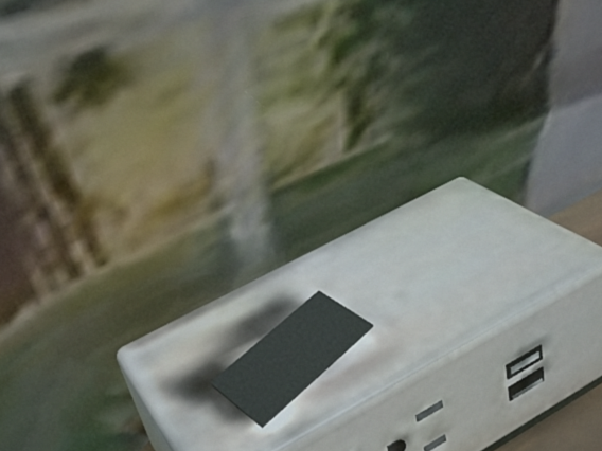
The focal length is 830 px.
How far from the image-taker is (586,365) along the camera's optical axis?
0.26 meters

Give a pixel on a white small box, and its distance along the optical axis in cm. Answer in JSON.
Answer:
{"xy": [322, 413], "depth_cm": 21.8}

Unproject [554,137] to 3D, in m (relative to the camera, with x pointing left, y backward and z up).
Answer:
(-0.101, -0.342, 0.036)

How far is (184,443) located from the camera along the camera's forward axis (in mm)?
218

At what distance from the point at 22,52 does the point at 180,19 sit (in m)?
0.04

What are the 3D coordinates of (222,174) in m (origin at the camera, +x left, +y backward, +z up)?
(0.025, -0.263, 0.016)

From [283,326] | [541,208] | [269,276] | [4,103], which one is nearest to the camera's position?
[4,103]

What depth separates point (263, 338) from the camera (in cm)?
24.5

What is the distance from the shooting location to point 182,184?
25.9 cm

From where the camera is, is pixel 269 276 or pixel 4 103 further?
pixel 269 276

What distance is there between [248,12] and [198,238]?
0.08 metres

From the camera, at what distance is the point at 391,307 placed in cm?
24.8

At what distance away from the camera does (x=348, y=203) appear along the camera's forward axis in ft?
0.99

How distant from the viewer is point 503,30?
28.4 centimetres

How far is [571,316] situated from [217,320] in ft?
0.34

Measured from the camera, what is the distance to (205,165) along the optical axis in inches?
10.16

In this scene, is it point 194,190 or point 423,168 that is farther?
point 423,168

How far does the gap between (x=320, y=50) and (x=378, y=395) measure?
10.3cm
